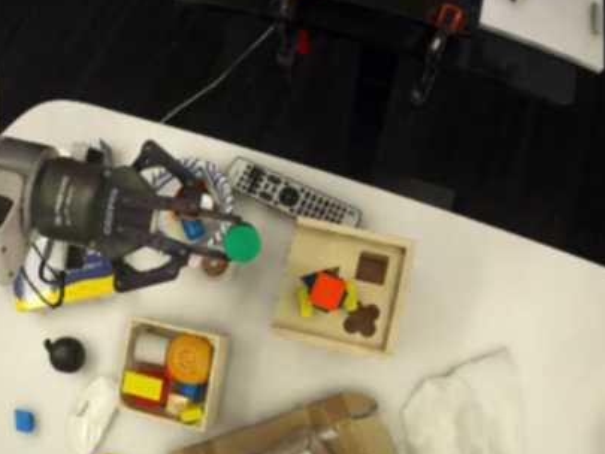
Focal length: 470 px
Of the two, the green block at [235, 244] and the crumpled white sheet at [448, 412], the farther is the crumpled white sheet.
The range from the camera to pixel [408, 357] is six hundred thirty-two millimetres.
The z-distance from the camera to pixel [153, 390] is five hundred eighty-five millimetres.
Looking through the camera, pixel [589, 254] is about one thousand three hundred fifty-two millimetres away.
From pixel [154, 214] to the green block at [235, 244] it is seventy-seven millimetres.
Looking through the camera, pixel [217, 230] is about six hundred forty-eight millimetres away.
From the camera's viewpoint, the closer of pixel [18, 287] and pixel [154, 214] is pixel [154, 214].
